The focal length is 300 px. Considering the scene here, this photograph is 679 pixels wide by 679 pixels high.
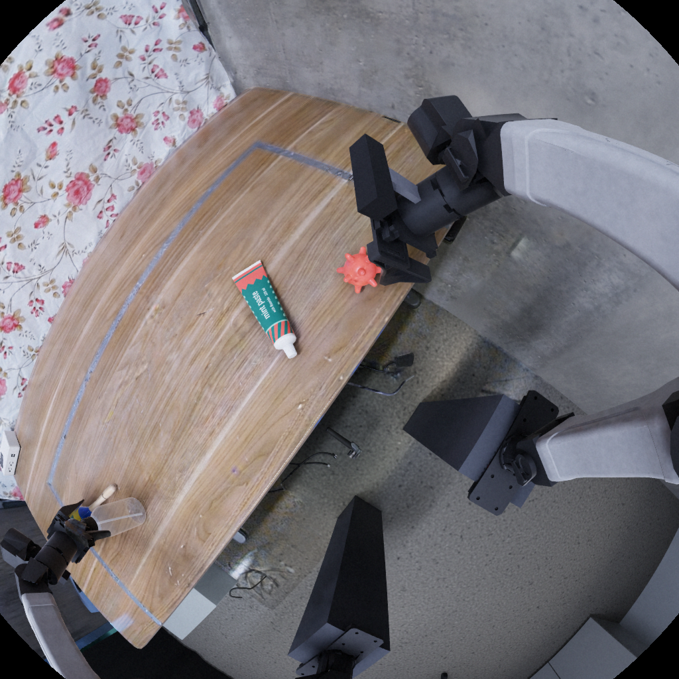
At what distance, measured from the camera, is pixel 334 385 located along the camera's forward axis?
17.77 inches

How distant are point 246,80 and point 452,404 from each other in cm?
113.5

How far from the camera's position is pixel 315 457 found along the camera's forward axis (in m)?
1.259

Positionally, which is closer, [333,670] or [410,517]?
[333,670]

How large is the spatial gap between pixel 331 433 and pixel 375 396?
1.419ft

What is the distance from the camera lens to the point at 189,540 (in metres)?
0.414

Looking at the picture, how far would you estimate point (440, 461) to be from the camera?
3.922 ft

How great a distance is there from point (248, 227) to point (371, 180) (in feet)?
1.213

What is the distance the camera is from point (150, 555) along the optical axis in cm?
41.0

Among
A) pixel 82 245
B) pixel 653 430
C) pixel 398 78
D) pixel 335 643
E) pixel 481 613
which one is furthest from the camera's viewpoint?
pixel 481 613

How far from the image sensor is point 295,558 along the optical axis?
1.154 metres

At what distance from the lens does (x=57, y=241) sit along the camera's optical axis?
48.7 centimetres

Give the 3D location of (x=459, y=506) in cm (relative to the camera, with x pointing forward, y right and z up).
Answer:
(113.6, 53.9, -75.4)

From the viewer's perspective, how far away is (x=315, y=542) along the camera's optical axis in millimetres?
1167

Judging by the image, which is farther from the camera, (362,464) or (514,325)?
(362,464)

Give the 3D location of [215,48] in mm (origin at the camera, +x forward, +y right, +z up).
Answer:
(495, -338, 795)

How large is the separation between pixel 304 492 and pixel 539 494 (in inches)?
44.51

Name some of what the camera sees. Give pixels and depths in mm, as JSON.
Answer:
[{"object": "white box", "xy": [15, 443], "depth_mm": 484}, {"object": "red spiky ball", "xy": [359, 268], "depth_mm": 429}, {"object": "clear spray bottle", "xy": [120, 513], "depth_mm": 367}]
